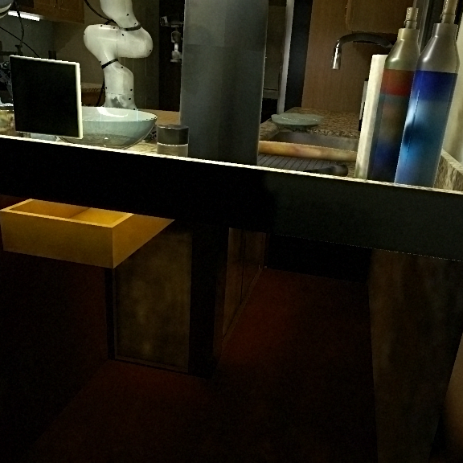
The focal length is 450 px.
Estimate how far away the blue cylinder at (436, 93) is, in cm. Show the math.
Actual span ~ 6.6 cm
Endpoints: (411, 88), (453, 97)
Apparent span = sqrt((453 - 411)**2 + (97 - 88)**2) = 43 px
Distance = focal length * actual span / apparent span = 450 * 6.6 / 43 = 69.1 cm
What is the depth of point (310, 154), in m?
1.302
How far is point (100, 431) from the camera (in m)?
1.338
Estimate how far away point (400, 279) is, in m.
1.388
